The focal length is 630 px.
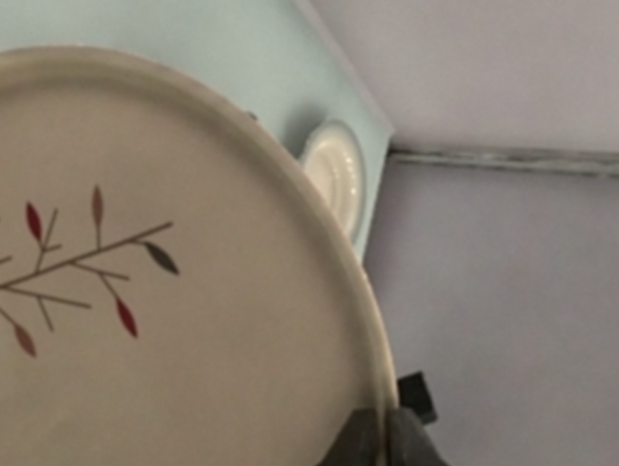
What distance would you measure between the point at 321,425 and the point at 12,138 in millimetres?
123

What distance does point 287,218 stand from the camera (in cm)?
16.1

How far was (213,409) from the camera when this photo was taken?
168 mm

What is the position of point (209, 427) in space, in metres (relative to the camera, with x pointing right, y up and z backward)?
(-0.026, -0.053, -0.168)

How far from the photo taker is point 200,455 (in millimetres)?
169

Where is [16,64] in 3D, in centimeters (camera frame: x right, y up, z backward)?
(-7.9, 4.4, -19.0)

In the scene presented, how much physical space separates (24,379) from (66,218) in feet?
0.164

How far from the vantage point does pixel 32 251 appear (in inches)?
7.61

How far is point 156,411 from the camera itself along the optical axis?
6.89 inches

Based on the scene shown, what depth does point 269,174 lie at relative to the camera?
163 millimetres

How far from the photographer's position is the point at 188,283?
0.565ft

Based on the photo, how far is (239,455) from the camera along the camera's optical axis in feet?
0.538

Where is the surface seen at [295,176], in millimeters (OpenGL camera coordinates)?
(-2, 12, -152)

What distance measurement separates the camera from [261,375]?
162mm
